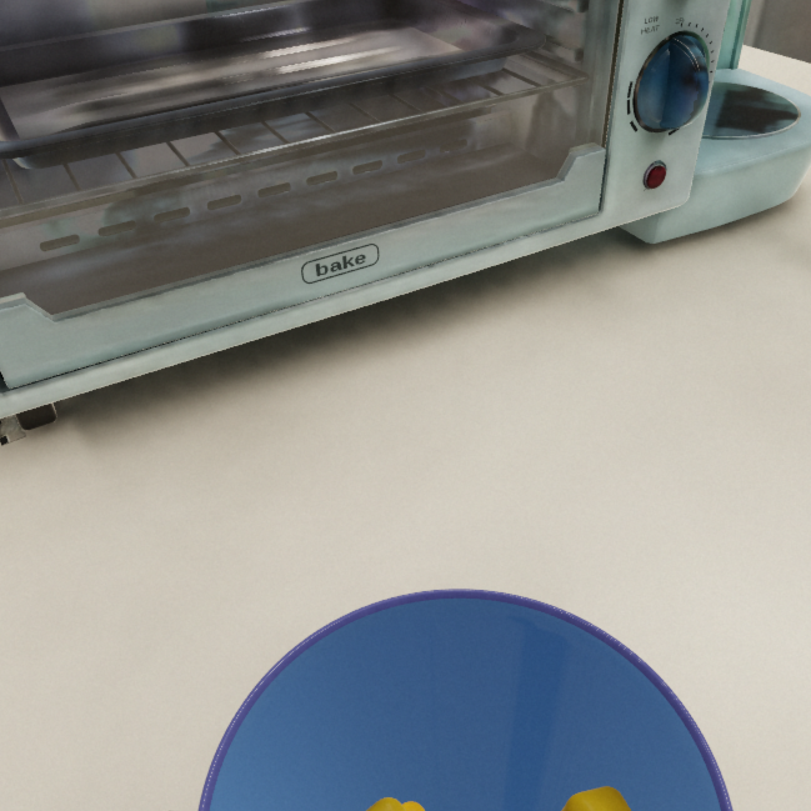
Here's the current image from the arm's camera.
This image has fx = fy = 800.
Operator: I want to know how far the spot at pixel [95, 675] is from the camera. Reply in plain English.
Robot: Measured from the camera, the spot at pixel [95, 675] is 22.7 centimetres away.
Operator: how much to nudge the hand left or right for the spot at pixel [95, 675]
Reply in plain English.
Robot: Lining my fingers up with the spot at pixel [95, 675] takes a sideways move of 9.4 centimetres to the left.
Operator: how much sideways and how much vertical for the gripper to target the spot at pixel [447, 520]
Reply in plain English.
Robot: The end effector points straight at the spot at pixel [447, 520] after shifting 0.8 centimetres to the right and 0.6 centimetres up.
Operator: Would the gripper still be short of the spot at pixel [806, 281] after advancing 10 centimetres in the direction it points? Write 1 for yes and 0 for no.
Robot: 1
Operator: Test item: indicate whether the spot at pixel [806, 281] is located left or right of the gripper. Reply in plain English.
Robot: From the hand's current position, the spot at pixel [806, 281] is to the right.
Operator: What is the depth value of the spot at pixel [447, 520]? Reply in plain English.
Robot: The estimated depth of the spot at pixel [447, 520] from the camera is 26.8 centimetres.
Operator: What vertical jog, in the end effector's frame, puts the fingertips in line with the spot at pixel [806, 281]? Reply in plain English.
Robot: The TCP, moving up or down in the tool frame to center on the spot at pixel [806, 281], needs to go 7.4 centimetres up.
